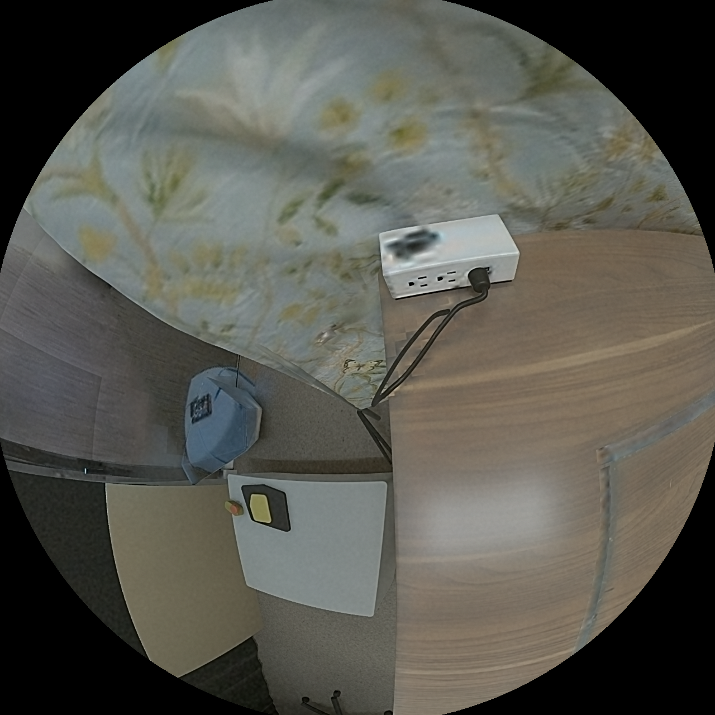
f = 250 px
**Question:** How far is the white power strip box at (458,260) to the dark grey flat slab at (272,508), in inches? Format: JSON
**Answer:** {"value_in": 38.1}

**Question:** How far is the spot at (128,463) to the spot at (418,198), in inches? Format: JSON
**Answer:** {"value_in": 49.3}

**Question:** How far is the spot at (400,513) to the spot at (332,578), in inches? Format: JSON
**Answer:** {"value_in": 30.8}

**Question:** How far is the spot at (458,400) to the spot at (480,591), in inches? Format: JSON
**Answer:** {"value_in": 7.6}

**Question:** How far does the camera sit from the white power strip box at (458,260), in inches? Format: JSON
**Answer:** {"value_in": 8.3}

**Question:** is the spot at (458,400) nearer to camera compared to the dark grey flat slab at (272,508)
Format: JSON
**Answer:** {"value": true}

